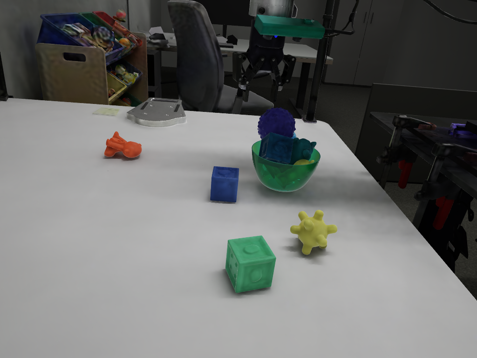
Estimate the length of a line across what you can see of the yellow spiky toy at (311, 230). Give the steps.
Physical size ~ 6.5 cm
Edge pixels: (299, 218), (326, 246)
Size in pixels = sqrt((326 - 299)**2 + (246 - 218)**2) = 39 px
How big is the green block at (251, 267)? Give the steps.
Physical size ~ 7.4 cm
Edge pixels: (247, 237), (254, 289)
Size in pixels = sqrt((254 - 247)**2 + (289 - 237)**2) = 52 px
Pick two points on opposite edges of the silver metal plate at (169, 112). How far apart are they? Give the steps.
Physical size ~ 18.3 cm
Edge pixels: (127, 112), (184, 112)
Size in pixels = 184 - 127 = 57 px
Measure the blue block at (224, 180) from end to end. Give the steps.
Physical size ~ 7.3 cm
Edge pixels: (223, 201), (225, 166)
Size in pixels = sqrt((225 - 223)**2 + (201 - 166)**2) = 35 px
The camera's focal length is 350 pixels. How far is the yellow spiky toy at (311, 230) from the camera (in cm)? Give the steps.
Depth = focal length * physical size / size in pixels = 350 * 6.5 / 39 = 58.3 cm
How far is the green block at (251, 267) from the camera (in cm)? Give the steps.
Depth = focal length * physical size / size in pixels = 350 * 7.4 / 52 = 49.8 cm
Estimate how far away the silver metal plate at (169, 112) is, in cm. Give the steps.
Depth = focal length * physical size / size in pixels = 350 * 18.3 / 57 = 112.4 cm
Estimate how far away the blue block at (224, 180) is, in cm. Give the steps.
Depth = focal length * physical size / size in pixels = 350 * 7.3 / 35 = 73.0 cm
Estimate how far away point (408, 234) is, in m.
0.660
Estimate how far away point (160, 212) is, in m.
0.657
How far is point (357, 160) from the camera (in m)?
0.974
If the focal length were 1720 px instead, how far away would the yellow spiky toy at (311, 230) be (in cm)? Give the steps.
Depth = focal length * physical size / size in pixels = 1720 * 6.5 / 39 = 286.7 cm
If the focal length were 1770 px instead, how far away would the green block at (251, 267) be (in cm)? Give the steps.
Depth = focal length * physical size / size in pixels = 1770 * 7.4 / 52 = 251.9 cm
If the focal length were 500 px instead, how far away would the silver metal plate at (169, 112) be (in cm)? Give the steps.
Depth = focal length * physical size / size in pixels = 500 * 18.3 / 57 = 160.5 cm
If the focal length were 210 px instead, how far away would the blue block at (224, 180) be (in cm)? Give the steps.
Depth = focal length * physical size / size in pixels = 210 * 7.3 / 35 = 43.8 cm
